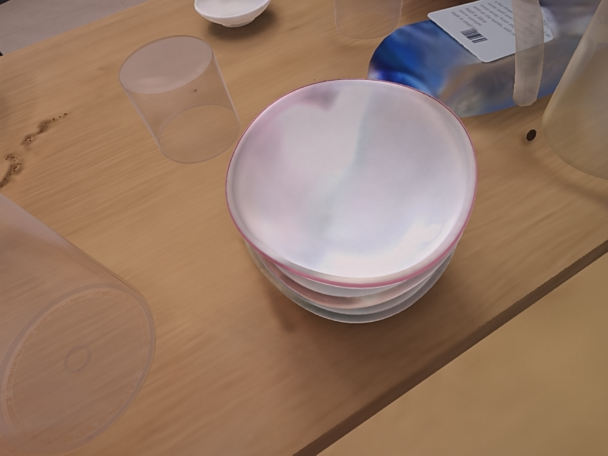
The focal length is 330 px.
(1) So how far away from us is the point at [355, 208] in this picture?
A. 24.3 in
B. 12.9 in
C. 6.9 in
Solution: C.
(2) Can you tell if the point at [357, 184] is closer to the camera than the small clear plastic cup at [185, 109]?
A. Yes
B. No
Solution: A.
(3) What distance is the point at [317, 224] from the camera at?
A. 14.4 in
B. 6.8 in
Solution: B.
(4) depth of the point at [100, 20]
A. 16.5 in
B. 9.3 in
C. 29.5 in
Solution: A.
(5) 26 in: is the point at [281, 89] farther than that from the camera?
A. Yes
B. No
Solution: B.
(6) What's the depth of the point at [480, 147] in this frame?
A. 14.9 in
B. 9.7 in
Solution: B.
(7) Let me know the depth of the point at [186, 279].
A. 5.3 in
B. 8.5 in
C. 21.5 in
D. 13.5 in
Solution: B.
